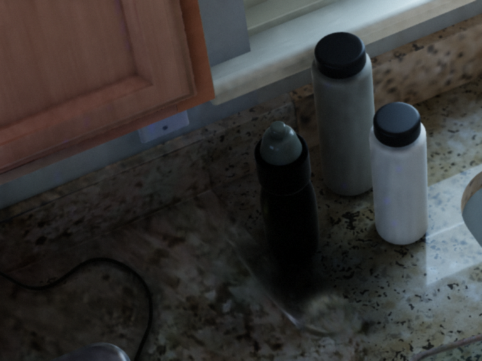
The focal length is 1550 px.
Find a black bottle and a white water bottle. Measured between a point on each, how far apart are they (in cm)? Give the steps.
Black bottle: pixel (289, 215), depth ~ 193.4 cm
White water bottle: pixel (410, 185), depth ~ 192.6 cm
Offset in the image plane ~ 15.6 cm
Depth offset = 193.4 - 192.6 = 0.8 cm
Distance = sqrt(offset in the image plane**2 + depth offset**2) = sqrt(15.6**2 + 0.8**2) = 15.6 cm
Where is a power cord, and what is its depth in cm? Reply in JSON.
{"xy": [91, 260], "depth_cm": 205.4}
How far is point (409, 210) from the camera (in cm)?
196.2
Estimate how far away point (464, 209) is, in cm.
210.9
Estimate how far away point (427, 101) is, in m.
2.178
